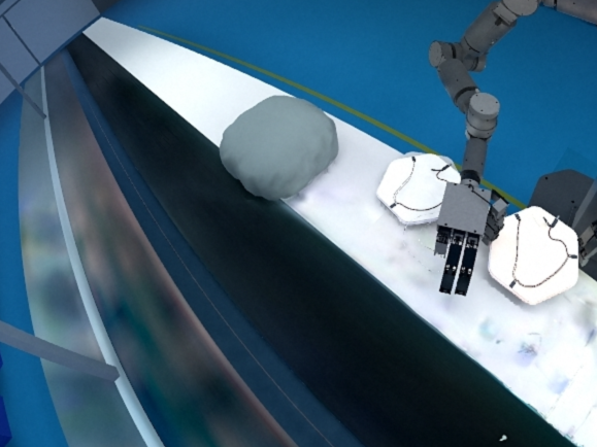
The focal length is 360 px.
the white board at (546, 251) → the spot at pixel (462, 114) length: 1.545 metres
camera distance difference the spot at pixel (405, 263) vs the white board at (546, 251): 0.168 metres
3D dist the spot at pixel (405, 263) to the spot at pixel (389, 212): 0.152 metres
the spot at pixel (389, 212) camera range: 0.904 metres
